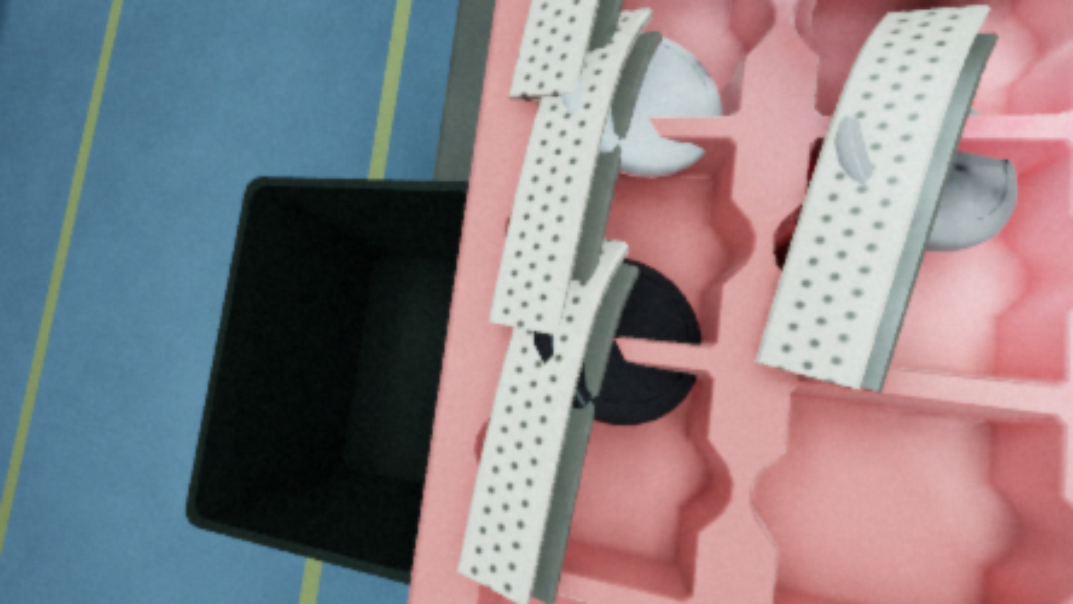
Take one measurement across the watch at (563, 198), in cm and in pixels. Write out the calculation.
Physical size ~ 9.7 cm
Endpoints: (495, 283), (686, 48)
Size in the image = sqrt((686 - 495)**2 + (283 - 48)**2) = 303 px
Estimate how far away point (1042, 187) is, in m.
0.123
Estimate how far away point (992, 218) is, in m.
0.120
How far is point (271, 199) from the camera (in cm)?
86.1
